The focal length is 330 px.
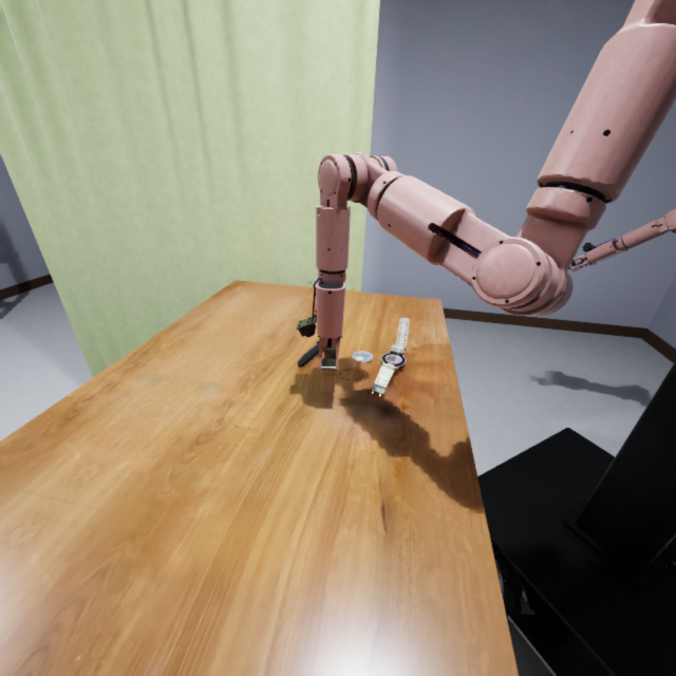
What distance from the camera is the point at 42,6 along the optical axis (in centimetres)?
87.3

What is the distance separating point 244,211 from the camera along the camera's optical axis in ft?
3.39

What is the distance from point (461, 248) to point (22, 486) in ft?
2.03

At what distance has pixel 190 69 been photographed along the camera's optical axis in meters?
0.90

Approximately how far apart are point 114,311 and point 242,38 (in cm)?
105.5

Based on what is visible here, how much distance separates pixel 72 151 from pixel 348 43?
934 millimetres

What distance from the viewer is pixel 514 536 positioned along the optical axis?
81.1cm

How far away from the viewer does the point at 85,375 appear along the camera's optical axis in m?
1.86

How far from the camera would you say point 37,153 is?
1078 millimetres

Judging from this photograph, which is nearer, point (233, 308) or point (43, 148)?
point (233, 308)

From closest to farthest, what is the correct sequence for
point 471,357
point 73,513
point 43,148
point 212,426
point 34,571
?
point 34,571, point 73,513, point 212,426, point 43,148, point 471,357

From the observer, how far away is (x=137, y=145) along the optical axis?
3.266ft

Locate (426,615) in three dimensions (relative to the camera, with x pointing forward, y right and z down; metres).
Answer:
(0.317, 0.086, 0.269)

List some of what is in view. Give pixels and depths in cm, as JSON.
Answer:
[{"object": "white strap watch", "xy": [396, 355], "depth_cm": 70.2}]

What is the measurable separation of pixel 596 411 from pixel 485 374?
555mm

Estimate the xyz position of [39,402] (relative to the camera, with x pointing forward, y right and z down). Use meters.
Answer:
(1.652, -1.508, 0.328)

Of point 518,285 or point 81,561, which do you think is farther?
point 81,561

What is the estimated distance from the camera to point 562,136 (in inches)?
12.23
